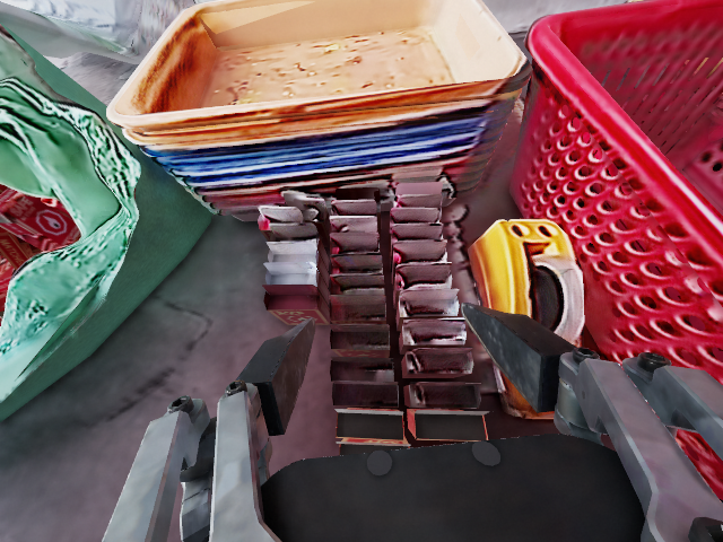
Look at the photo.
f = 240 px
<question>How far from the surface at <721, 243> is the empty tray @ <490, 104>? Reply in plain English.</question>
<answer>Straight-line distance, the empty tray @ <490, 104> to the surface at <721, 243>: 18.7 centimetres.</answer>
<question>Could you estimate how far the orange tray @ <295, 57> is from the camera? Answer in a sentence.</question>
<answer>Judging by eye, the orange tray @ <295, 57> is 39.1 centimetres from the camera.</answer>
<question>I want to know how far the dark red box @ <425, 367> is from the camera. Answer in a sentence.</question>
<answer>From the lens, the dark red box @ <425, 367> is about 23.7 centimetres away.</answer>
